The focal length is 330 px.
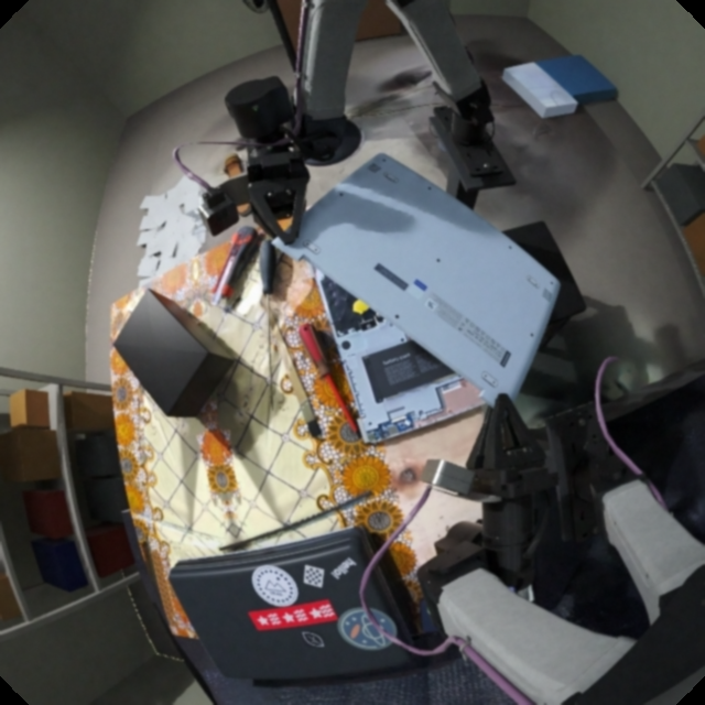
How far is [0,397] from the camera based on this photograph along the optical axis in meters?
0.994

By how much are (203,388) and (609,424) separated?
1.191 m

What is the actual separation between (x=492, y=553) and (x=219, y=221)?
474 millimetres

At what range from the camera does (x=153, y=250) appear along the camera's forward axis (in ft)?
5.606

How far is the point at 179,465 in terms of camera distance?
52.6cm

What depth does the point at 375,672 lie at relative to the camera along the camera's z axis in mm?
415

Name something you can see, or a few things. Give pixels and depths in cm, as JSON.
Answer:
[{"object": "utility knife", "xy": [241, 250], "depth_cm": 55.7}, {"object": "grey laptop back cover", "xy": [478, 313], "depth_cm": 34.9}, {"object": "red screwdriver", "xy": [313, 346], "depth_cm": 49.7}, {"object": "black box", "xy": [158, 359], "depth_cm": 47.2}, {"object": "long screwdriver", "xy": [271, 258], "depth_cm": 53.5}, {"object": "long flat strip", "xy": [303, 405], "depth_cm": 50.7}]

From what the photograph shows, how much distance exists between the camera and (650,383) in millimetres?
1166

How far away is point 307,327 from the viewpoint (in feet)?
1.653

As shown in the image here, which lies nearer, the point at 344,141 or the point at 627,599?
the point at 627,599

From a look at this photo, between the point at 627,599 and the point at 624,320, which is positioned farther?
the point at 624,320

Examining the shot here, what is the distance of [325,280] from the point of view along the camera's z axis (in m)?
0.527

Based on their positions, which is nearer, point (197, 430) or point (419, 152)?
point (197, 430)

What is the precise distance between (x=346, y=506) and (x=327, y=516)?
0.035 metres

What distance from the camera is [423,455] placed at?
469mm

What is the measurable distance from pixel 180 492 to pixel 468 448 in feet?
1.677

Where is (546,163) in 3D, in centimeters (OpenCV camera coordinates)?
(112.3, -109.1, 145.5)

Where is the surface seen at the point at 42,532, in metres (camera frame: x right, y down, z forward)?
(-1.401, 0.814, 0.851)
